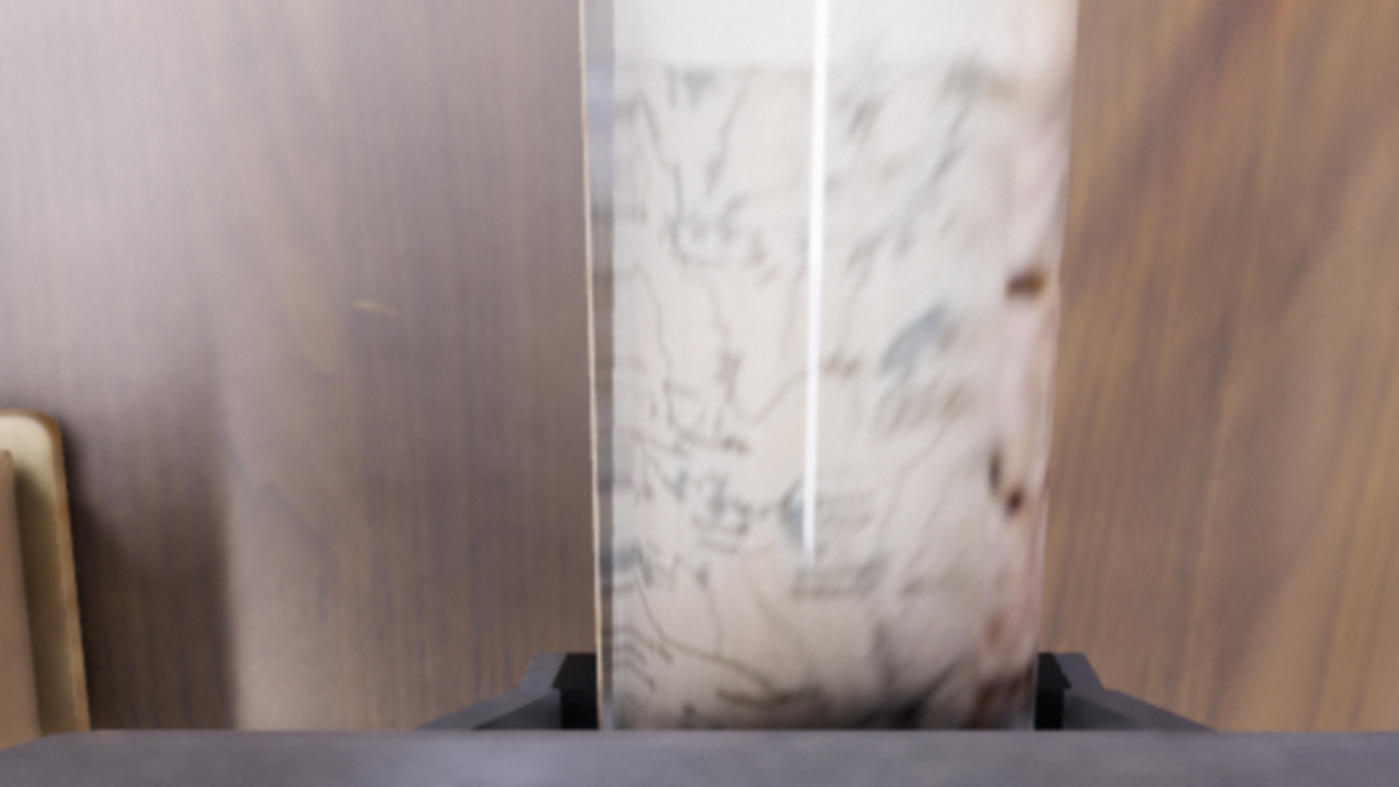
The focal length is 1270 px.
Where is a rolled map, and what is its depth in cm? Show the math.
Pixel: (798, 373)
Edge pixels: (588, 314), (1059, 314)
Size in the image = 1059 - 588 = 471 px
Actual size ~ 6.0 cm
Depth = focal length * actual size / size in the image = 1270 * 6.0 / 471 = 16.2 cm
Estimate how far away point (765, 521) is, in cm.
15.5
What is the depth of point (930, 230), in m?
0.148
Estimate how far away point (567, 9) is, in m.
0.293
